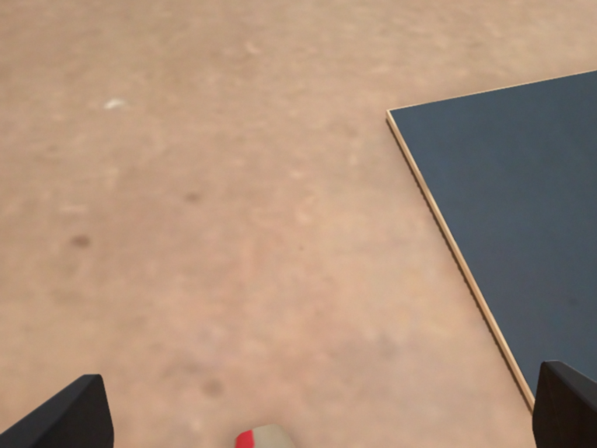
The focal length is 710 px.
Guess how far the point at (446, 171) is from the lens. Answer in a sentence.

The estimated depth of the point at (446, 171) from the camera is 26.1 cm.

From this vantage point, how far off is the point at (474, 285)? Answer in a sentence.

In this image, the depth of the point at (474, 285) is roughly 23.1 cm.

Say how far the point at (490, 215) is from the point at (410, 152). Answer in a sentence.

Measured in 3D, the distance from the point at (490, 215) to the point at (410, 152) is 4.0 cm.

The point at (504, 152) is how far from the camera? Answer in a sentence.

The image puts the point at (504, 152) at a depth of 26.7 cm.

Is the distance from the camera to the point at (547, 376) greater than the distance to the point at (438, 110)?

No.

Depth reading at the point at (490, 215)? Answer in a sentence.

Looking through the camera, the point at (490, 215) is about 24.8 cm away.

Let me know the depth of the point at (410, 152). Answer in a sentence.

The estimated depth of the point at (410, 152) from the camera is 26.7 cm.

